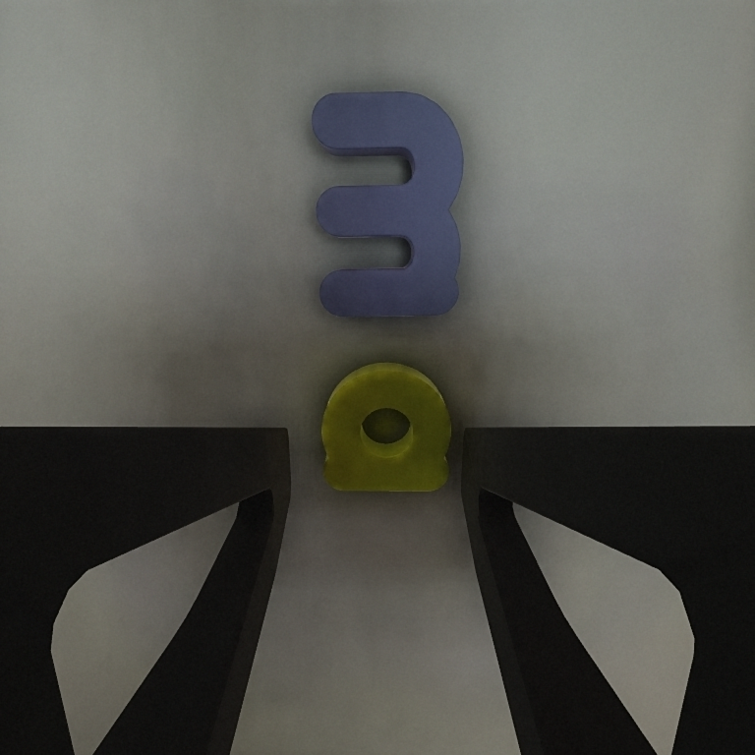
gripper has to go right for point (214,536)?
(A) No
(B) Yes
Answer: A
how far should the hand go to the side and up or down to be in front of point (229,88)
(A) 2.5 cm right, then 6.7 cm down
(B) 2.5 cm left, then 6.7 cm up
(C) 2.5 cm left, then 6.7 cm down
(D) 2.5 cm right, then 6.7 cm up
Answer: B
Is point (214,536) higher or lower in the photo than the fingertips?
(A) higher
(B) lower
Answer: B
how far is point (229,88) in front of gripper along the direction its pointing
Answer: 0.6 cm.
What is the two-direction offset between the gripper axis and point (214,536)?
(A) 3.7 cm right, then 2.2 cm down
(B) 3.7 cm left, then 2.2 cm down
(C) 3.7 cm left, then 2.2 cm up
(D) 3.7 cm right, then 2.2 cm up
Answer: B
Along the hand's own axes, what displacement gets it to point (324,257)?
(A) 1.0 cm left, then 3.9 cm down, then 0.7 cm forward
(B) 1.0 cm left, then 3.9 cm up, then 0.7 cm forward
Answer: B
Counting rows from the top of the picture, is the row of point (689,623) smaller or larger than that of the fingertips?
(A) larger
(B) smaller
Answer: A
